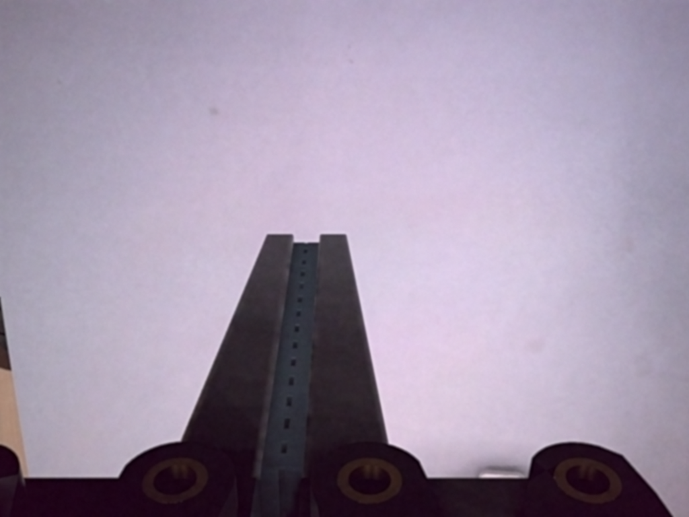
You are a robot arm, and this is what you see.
Please tell me whether point (x=376, y=406) or point (x=371, y=497) is farther from the camera.
a. point (x=371, y=497)
b. point (x=376, y=406)
b
What depth does the camera see point (x=325, y=411) at?
a. 54 millimeters
b. 90 millimeters
c. 148 millimeters
b
Could you estimate how far point (x=286, y=397) is from the camera?
a. 94 millimeters
b. 43 millimeters
a
Estimate depth: point (x=546, y=512).
a. 114 millimeters
b. 68 millimeters
b
Quick one: depth of point (x=559, y=475)?
a. 72 millimeters
b. 42 millimeters
a
What's the z-distance of point (x=406, y=495) from the camera?
a. 40 millimeters
b. 120 millimeters
c. 70 millimeters
d. 208 millimeters
c
